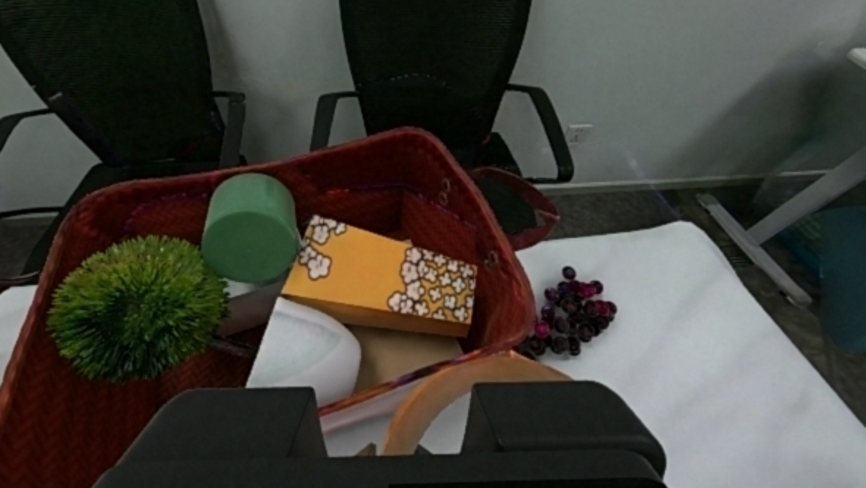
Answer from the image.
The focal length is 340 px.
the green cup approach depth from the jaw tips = 174 millimeters
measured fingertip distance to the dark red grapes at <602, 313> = 351 millimeters
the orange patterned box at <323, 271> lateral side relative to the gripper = left
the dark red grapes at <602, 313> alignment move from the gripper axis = 245 millimeters to the right, 84 millimeters down
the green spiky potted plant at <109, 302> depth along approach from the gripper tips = 118 millimeters
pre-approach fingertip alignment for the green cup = 116 millimeters to the left, 36 millimeters up
